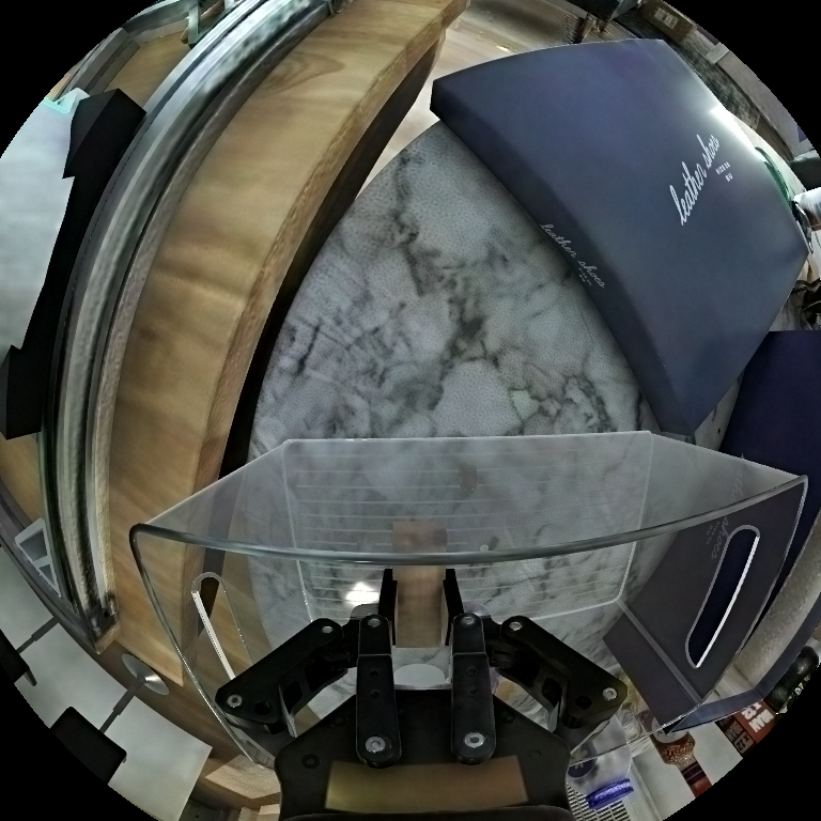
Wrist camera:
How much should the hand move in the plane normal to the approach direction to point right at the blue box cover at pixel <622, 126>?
137 mm right, 280 mm up
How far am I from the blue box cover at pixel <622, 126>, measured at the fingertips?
around 312 mm
